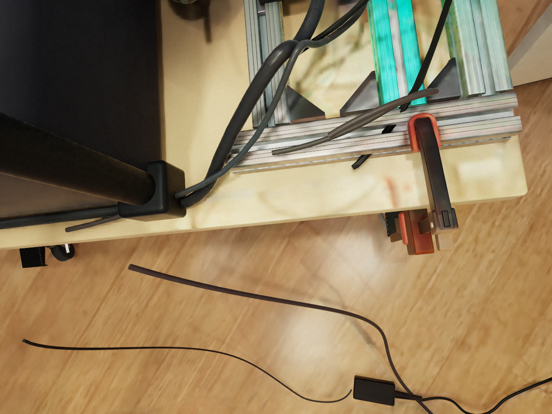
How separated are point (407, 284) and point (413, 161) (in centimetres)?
74.6

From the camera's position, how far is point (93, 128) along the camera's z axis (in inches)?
12.04

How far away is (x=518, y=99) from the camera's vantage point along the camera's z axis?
1046 mm

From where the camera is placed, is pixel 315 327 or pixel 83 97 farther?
pixel 315 327

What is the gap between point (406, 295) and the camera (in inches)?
40.89

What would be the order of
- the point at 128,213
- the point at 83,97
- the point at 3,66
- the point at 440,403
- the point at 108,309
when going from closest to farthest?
the point at 3,66
the point at 83,97
the point at 128,213
the point at 440,403
the point at 108,309

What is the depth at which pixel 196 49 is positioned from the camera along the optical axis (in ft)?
1.456

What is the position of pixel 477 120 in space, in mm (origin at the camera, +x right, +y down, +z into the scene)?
(187, -81, 349)

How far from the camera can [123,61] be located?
360 millimetres

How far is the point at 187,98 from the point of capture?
1.437 feet

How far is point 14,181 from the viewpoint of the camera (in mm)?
287

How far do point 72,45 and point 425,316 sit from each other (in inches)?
40.03

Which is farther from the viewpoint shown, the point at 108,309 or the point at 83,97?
the point at 108,309

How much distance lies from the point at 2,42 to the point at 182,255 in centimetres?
98.4

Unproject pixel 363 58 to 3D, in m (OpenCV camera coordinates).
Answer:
(0.094, -0.159, 0.403)

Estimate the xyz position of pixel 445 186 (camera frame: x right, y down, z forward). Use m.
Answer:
(0.140, -0.017, 0.310)

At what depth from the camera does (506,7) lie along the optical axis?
1085mm

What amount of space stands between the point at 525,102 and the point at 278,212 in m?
0.988

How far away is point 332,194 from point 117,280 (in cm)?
103.6

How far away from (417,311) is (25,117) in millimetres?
1018

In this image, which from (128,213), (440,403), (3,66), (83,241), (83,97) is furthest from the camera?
(440,403)

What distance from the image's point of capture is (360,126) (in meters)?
0.333

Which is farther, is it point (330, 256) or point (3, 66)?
point (330, 256)
